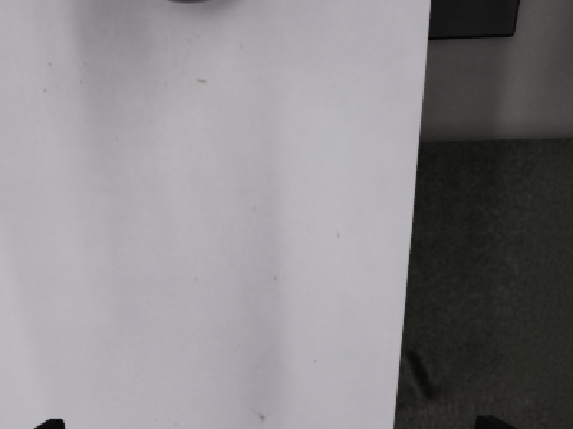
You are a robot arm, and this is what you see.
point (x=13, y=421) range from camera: 11.9 inches
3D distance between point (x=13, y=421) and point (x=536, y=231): 37.9 inches
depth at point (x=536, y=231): 39.4 inches
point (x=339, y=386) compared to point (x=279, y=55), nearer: point (x=279, y=55)
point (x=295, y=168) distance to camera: 10.1 inches
